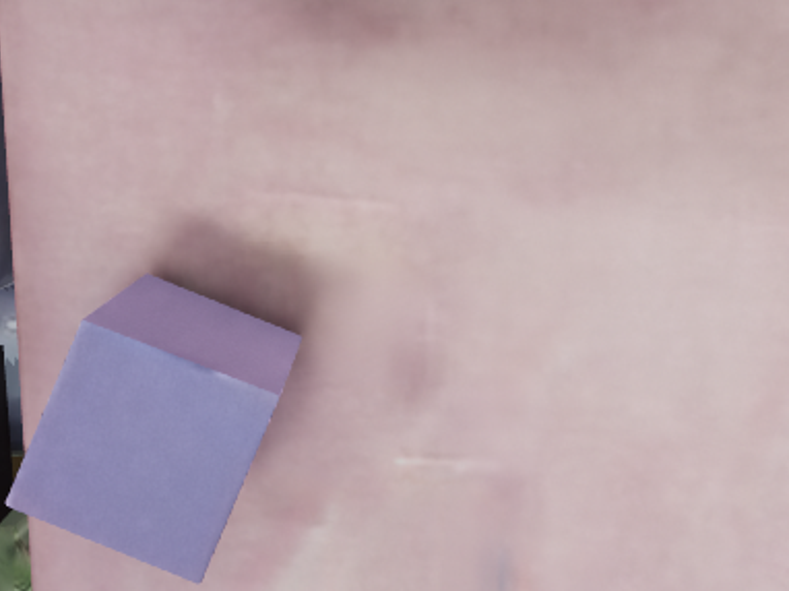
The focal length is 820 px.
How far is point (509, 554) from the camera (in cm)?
34.6
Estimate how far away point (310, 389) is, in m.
0.338
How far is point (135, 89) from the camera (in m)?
0.323
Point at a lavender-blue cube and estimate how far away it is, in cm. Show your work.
Location: (166, 486)
Edges: (102, 545), (206, 297)
Size in the image = sqrt((206 - 102)**2 + (545 - 297)**2) = 269 px
Actual size ~ 9.4 cm
Depth = focal length * actual size / size in the image = 820 * 9.4 / 269 = 28.7 cm
